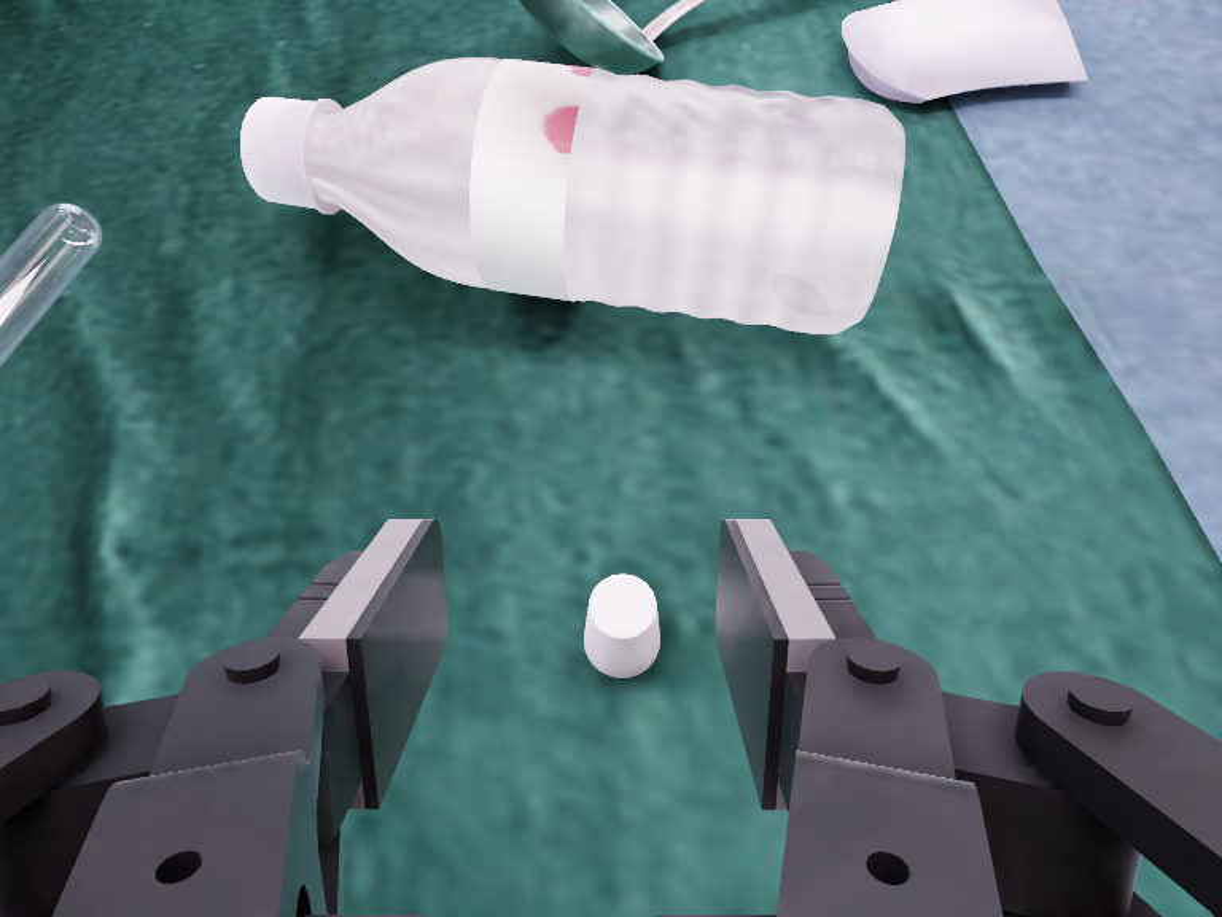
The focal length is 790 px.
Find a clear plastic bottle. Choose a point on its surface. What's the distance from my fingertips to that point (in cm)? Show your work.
Where the fingertips would meet: at (579, 591), depth: about 11.7 cm
Clear plastic bottle: at (564, 223), depth: about 21.6 cm
Forward = object depth - fingertip depth = 21.6 - 11.7 = 9.9 cm
Right of the fingertips: about -0.8 cm
Down from the fingertips: about -8.4 cm
Distance = sqrt(forward^2 + right^2 + down^2) = sqrt(9.9^2 + (-0.8)^2 + (-8.4)^2) = 13.0 cm
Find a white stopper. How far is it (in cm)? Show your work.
Location: (621, 626)
Edges: (585, 626), (658, 626)
Size in pixels = 658 - 585 = 73 px
True size: about 1.7 cm
Depth = focal length * true size / size in pixels = 790 * 1.7 / 73 = 18.4 cm
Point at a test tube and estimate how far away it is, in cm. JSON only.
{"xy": [66, 245], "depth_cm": 26.0}
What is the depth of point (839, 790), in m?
0.053
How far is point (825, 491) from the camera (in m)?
0.230
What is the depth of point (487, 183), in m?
0.214
